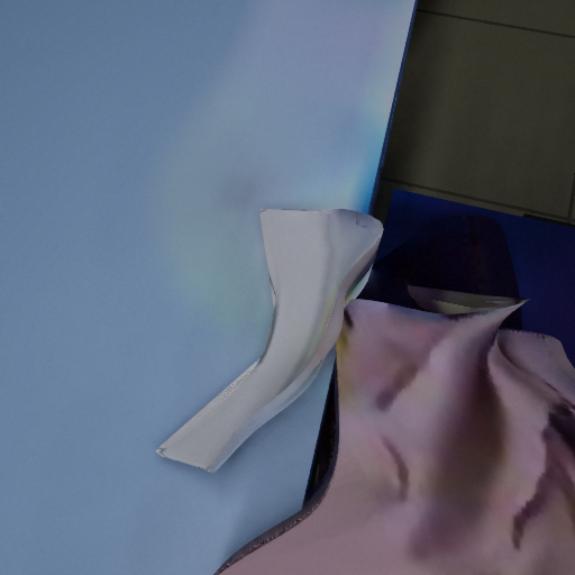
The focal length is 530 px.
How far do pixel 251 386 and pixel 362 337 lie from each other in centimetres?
10.0

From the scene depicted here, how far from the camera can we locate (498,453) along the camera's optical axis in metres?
0.391

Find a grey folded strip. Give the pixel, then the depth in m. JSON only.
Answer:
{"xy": [300, 336], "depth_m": 0.441}

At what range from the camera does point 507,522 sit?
36.5cm

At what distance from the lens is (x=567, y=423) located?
425mm

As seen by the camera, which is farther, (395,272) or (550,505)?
(395,272)

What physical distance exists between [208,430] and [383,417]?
0.463 feet

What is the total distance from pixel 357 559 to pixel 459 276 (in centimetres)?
34.4

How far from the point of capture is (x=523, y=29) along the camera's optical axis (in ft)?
4.559

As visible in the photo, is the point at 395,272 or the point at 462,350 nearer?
the point at 462,350

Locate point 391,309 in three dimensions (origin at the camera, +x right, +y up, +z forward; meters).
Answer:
(0.087, -0.018, 0.444)

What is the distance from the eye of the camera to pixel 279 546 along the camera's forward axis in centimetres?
33.9

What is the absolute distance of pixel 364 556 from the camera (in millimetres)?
343

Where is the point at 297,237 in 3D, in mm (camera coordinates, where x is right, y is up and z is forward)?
(8, 44, 465)

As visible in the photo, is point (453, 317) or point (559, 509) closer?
point (559, 509)

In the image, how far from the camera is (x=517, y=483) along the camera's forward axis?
38.1 centimetres

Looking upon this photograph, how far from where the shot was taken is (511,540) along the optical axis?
0.361 meters

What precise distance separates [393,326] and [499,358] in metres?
0.102
